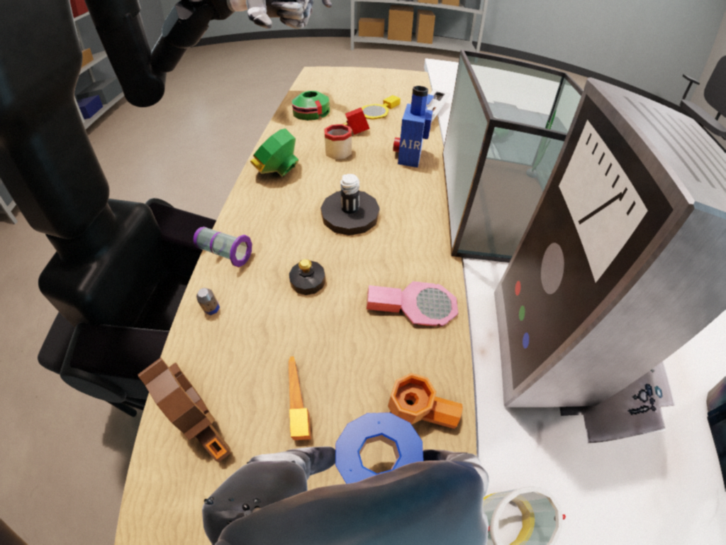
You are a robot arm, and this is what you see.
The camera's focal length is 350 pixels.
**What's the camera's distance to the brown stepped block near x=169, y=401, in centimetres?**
20.5

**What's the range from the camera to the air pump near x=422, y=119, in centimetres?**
40.8

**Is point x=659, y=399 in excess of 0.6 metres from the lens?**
Nope

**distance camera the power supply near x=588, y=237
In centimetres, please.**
16.8

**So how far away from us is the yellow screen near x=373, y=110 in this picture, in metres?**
0.553

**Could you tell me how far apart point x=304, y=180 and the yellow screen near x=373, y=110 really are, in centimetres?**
21.5

